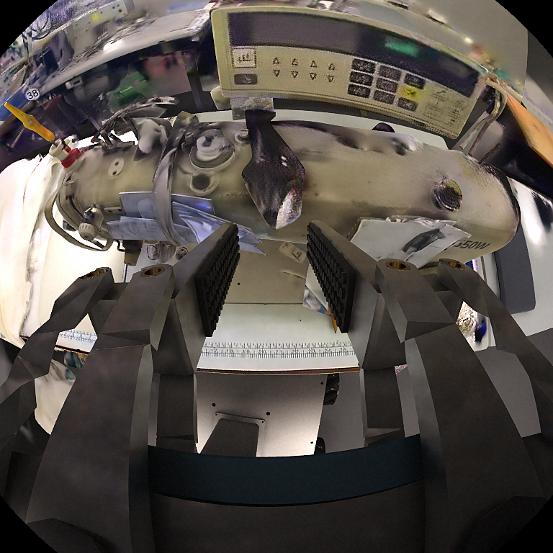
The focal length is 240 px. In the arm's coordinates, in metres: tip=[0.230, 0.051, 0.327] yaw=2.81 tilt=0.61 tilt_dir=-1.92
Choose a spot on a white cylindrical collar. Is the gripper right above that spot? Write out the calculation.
White cylindrical collar: pixel (62, 150)
Where the gripper would land: (271, 296)
Error right in the image ~ -0.192 m
Error up in the image ~ 0.102 m
Image right, in the arm's axes = (cos(yaw), sin(yaw)) = (cos(2.81), sin(2.81)) = (-0.946, 0.326)
Image up, in the arm's axes = (-sin(yaw), cos(yaw)) = (-0.326, -0.946)
Move = error right * image right + error up * image up = -0.192 * (-0.946, 0.326) + 0.102 * (-0.326, -0.946) = (0.148, -0.159) m
Target = tip + move = (0.230, 0.051) + (0.148, -0.159) = (0.378, -0.108) m
Distance to move = sqrt(0.148**2 + (-0.159)**2) = 0.217 m
Lined up (within 0.02 m)? 0.217 >= 0.02, so no
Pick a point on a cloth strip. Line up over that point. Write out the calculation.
Cloth strip: pixel (171, 150)
Where the gripper would land: (271, 296)
Error right in the image ~ -0.077 m
Error up in the image ~ 0.085 m
Image right, in the arm's axes = (cos(yaw), sin(yaw)) = (cos(2.81), sin(2.81)) = (-0.946, 0.326)
Image up, in the arm's axes = (-sin(yaw), cos(yaw)) = (-0.326, -0.946)
Move = error right * image right + error up * image up = -0.077 * (-0.946, 0.326) + 0.085 * (-0.326, -0.946) = (0.045, -0.106) m
Target = tip + move = (0.230, 0.051) + (0.045, -0.106) = (0.275, -0.055) m
Distance to move = sqrt(0.045**2 + (-0.106)**2) = 0.115 m
Lined up already (within 0.02 m)? 0.115 >= 0.02, so no
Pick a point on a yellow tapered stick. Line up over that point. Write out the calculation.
Yellow tapered stick: pixel (47, 132)
Where the gripper would land: (271, 296)
Error right in the image ~ -0.188 m
Error up in the image ~ 0.101 m
Image right, in the arm's axes = (cos(yaw), sin(yaw)) = (cos(2.81), sin(2.81)) = (-0.946, 0.326)
Image up, in the arm's axes = (-sin(yaw), cos(yaw)) = (-0.326, -0.946)
Move = error right * image right + error up * image up = -0.188 * (-0.946, 0.326) + 0.101 * (-0.326, -0.946) = (0.145, -0.157) m
Target = tip + move = (0.230, 0.051) + (0.145, -0.157) = (0.375, -0.106) m
Distance to move = sqrt(0.145**2 + (-0.157)**2) = 0.214 m
Lined up already (within 0.02 m)? 0.214 >= 0.02, so no
